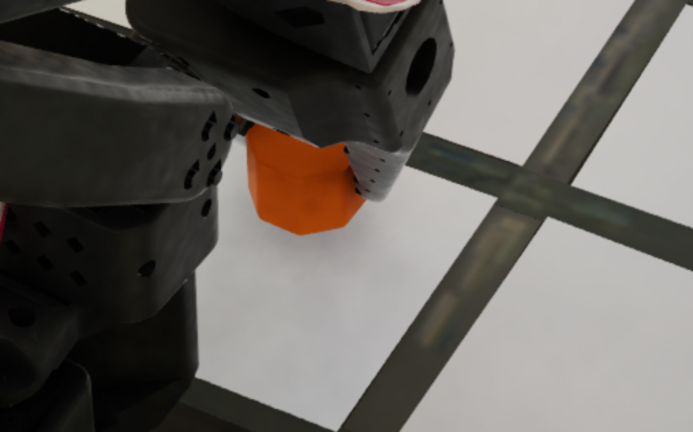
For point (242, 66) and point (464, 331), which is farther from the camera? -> point (464, 331)
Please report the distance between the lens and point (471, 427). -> approx. 24.4 in
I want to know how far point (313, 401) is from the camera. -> approx. 24.6 in
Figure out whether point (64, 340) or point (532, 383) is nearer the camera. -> point (64, 340)
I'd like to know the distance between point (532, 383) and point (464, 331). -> approx. 0.9 in
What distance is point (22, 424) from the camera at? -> approx. 20.3 in
